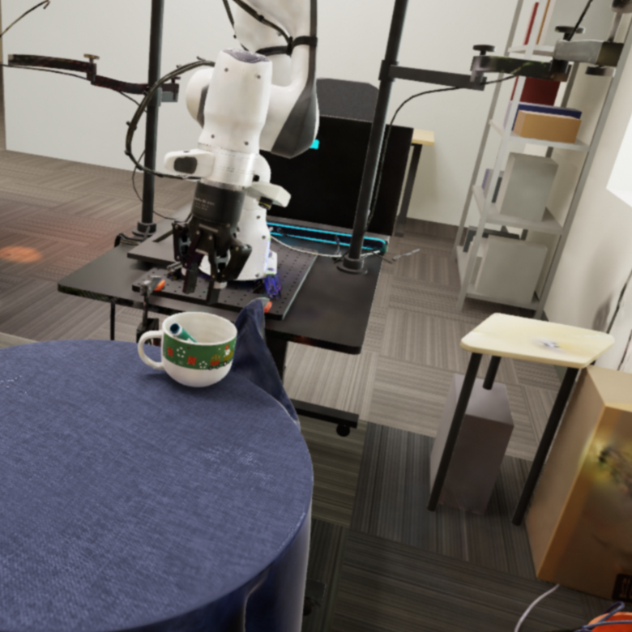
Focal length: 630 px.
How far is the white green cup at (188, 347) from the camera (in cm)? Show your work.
Real size ≈ 14.9 cm
Endpoints: (140, 338), (233, 356)
Size in the image = √((233 - 140)² + (356 - 338)²) = 95 px
Depth = focal length × real size / size in the image = 630 × 14.9 / 95 = 98.8 cm
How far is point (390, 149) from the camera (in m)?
1.529
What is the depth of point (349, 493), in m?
1.969
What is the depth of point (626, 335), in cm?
222.8
